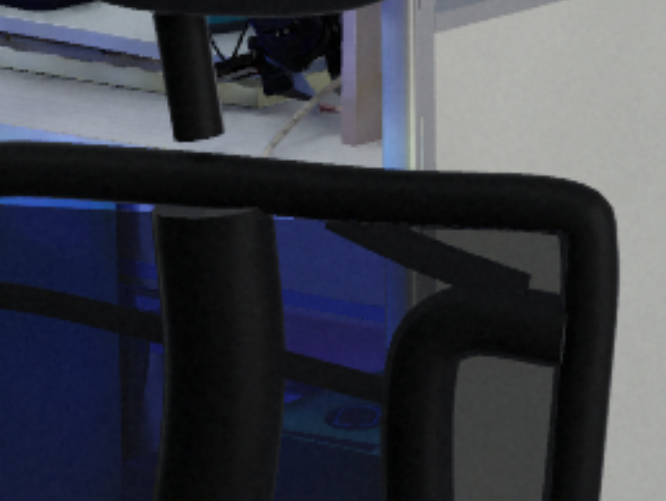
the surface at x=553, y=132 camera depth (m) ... 4.20
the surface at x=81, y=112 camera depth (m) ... 4.39
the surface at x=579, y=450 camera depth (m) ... 3.04
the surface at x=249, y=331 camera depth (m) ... 3.07
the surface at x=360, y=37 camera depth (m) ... 4.18
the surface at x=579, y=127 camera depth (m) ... 4.23
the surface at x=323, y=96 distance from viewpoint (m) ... 4.24
